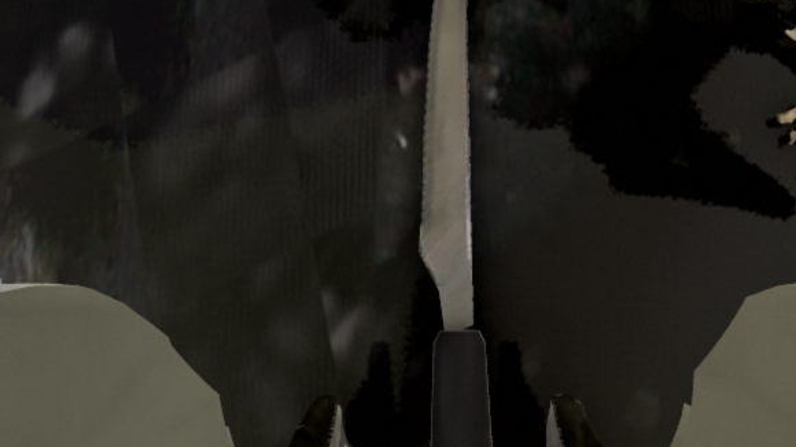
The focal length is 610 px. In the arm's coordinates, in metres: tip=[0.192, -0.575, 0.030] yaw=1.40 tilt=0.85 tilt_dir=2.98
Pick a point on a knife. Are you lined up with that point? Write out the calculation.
Knife: at (443, 117)
Spot straight below the gripper: (444, 383)
Offset right in the image ≈ -0.001 m
Offset up in the image ≈ 0.068 m
Image right, in the arm's axes = (cos(yaw), sin(yaw)) = (cos(1.40), sin(1.40)) = (0.170, 0.985)
Image up, in the arm's axes = (-sin(yaw), cos(yaw)) = (-0.985, 0.170)
Move = offset right · image right + offset up · image up = -0.001 · (0.170, 0.985) + 0.068 · (-0.985, 0.170) = (-0.067, 0.011) m
Goal = tip + move = (0.192, -0.575) + (-0.067, 0.011) = (0.125, -0.564) m
Length of the move = √((-0.067)² + 0.011²) = 0.068 m
Lined up (within 0.02 m)? 0.068 ≥ 0.02, so no
